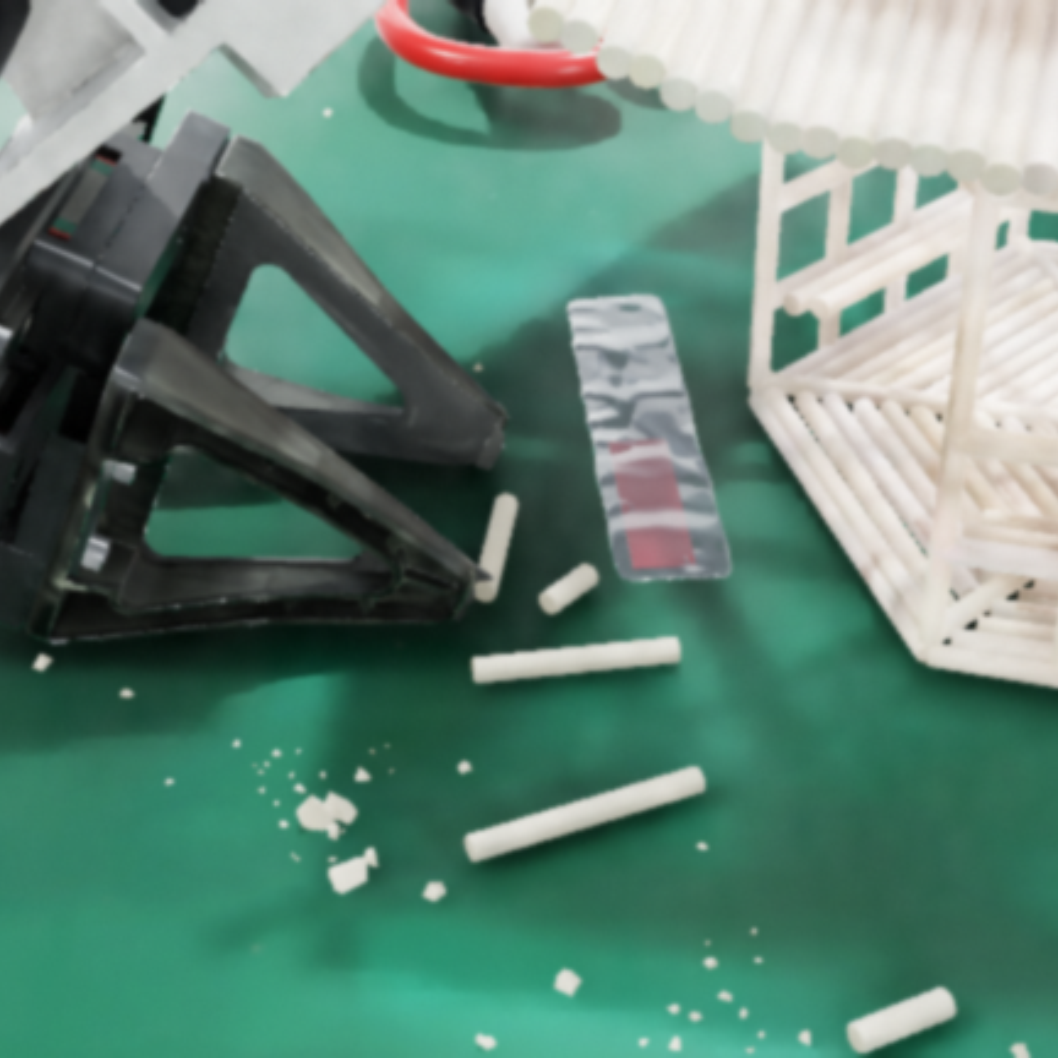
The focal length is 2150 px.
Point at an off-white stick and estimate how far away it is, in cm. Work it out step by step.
Location: (684, 782)
Endpoints: (466, 849), (702, 778)
Size in pixels = sqrt((702 - 466)^2 + (849 - 778)^2) = 246 px
True size ≈ 4.2 cm
Distance from the camera = focal length * true size / size in pixels = 2150 * 4.2 / 246 = 36.7 cm
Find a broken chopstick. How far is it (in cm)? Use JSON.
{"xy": [493, 542], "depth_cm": 40.9}
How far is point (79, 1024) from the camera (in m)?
0.320
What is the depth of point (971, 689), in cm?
37.5
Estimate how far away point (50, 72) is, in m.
0.371
